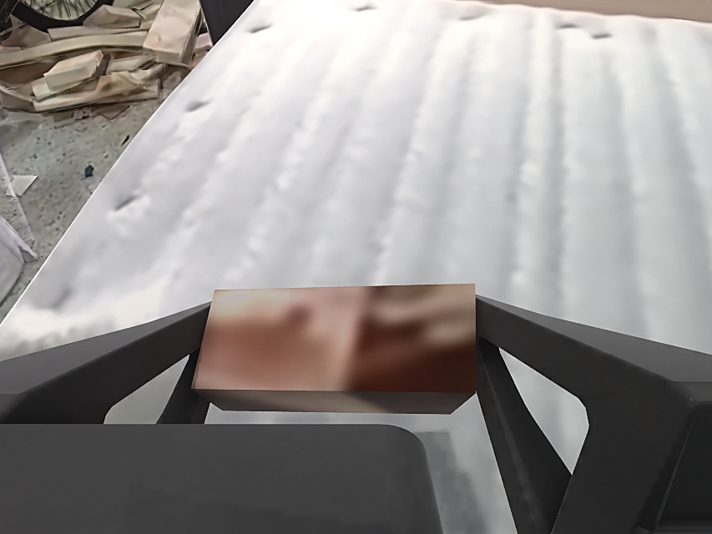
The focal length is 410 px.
pixel (402, 252) camera distance ... 0.212 m.
depth order pixel (402, 42) vs pixel (243, 369) - farther ... Pixel (402, 42).
camera-nearest of pixel (526, 392) and pixel (626, 128) ... Pixel (526, 392).
farther from lens, pixel (306, 276) or pixel (383, 388) ... Pixel (306, 276).
pixel (383, 388)–pixel (402, 42) distance ... 0.301 m.
straight-line distance pixel (526, 392) to pixel (626, 128) ... 0.187 m.
